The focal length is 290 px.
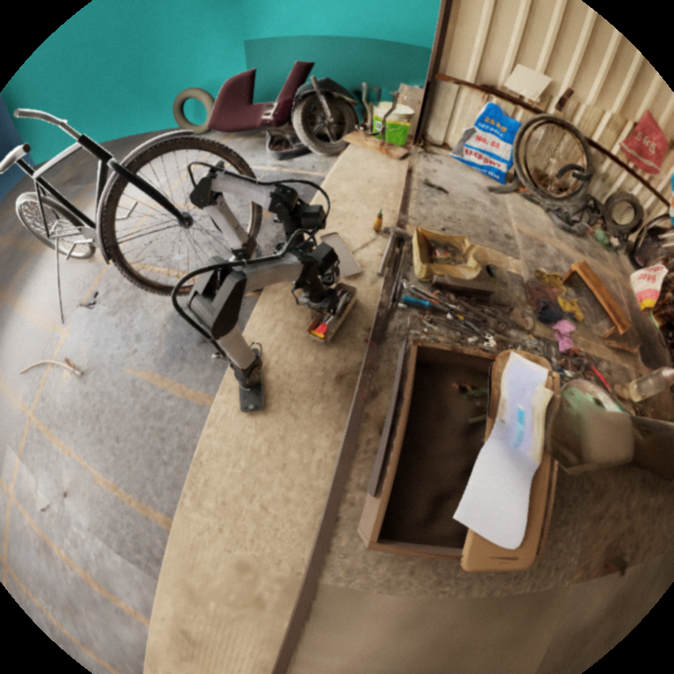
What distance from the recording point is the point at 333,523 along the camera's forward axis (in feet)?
2.175

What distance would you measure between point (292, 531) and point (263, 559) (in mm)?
125

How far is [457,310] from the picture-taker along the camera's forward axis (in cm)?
96.7

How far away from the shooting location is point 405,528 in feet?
1.809

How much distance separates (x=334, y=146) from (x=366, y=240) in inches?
41.75

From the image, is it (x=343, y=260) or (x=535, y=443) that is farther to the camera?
(x=343, y=260)

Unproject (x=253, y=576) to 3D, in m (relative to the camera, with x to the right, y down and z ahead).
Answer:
(-0.233, 0.665, 0.579)

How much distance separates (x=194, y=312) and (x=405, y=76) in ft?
7.161

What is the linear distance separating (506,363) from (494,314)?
428 mm

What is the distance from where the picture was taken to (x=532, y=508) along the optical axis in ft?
1.544

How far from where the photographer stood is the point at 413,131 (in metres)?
1.686

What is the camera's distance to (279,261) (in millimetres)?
576

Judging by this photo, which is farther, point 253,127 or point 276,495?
point 253,127

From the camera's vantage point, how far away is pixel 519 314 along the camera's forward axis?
0.975m

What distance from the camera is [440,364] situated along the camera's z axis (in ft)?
2.442

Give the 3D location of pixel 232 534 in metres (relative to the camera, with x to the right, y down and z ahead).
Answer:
(-0.294, 0.551, 0.634)

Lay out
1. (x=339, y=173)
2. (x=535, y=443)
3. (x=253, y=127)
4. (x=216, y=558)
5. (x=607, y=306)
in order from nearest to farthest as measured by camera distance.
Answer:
1. (x=535, y=443)
2. (x=216, y=558)
3. (x=607, y=306)
4. (x=339, y=173)
5. (x=253, y=127)
